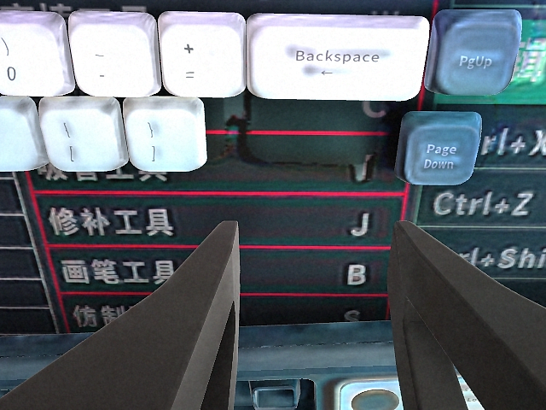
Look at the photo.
Q1. The backspace keycap @ (351, 70) closer than 20 mm to the fingertips? Yes or no?
A1. No.

Q2. Is the point at (283, 44) inside 20 mm of the manipulator's finger tips? Yes or no?
A2. No.

Q3. At what distance from the camera does the point at (1, 189) appear?
A3. Estimated at 156 mm.

